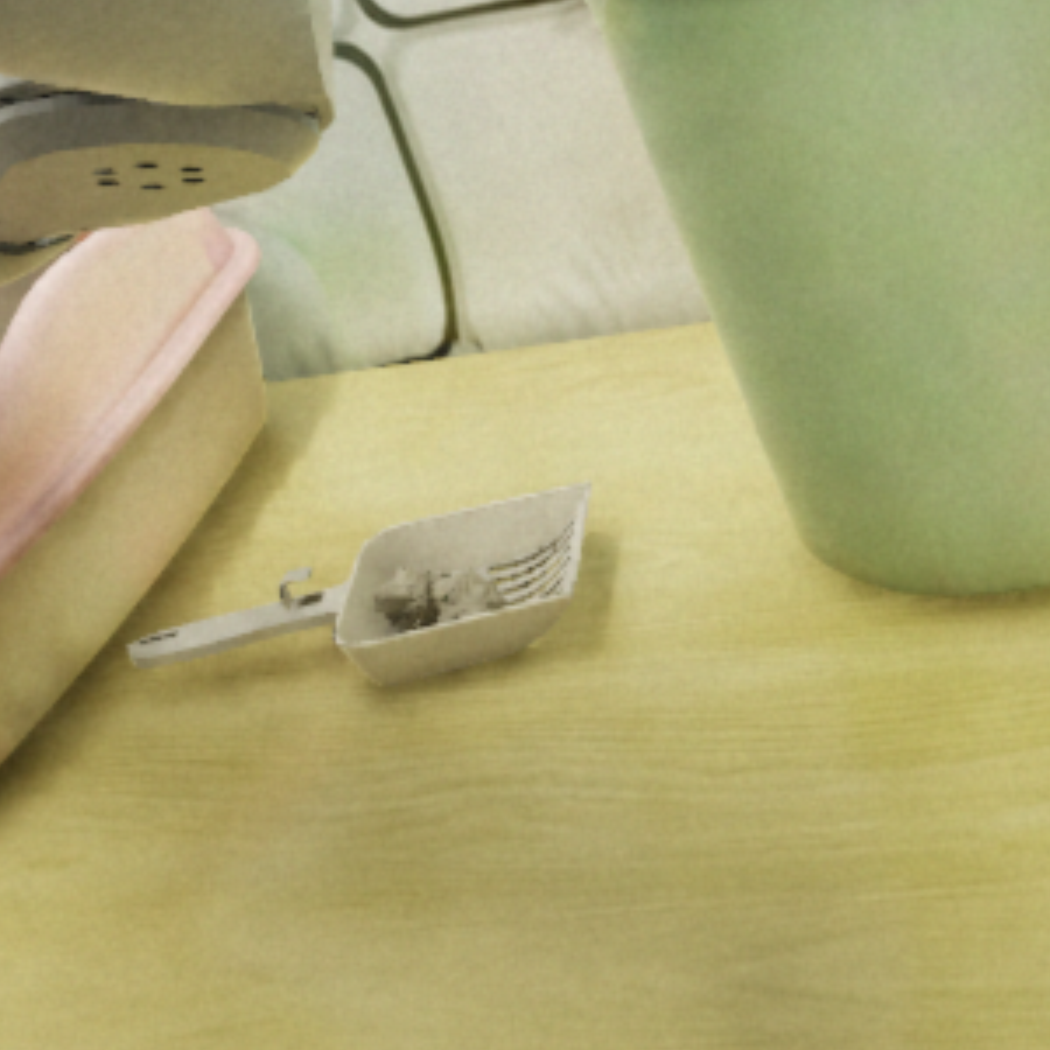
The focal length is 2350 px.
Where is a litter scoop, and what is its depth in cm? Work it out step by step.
Location: (474, 537)
Endpoints: (140, 668), (580, 558)
Apparent size = √((580 - 140)² + (668 - 558)²) = 454 px
Real size ≈ 21.0 cm
Distance = focal length · real size / apparent size = 2350 · 21.0 / 454 = 108.7 cm
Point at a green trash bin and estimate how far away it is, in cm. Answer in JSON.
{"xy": [1037, 323], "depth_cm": 88.0}
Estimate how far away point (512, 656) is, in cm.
102.0
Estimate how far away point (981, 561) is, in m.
0.934
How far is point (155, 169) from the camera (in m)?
0.735
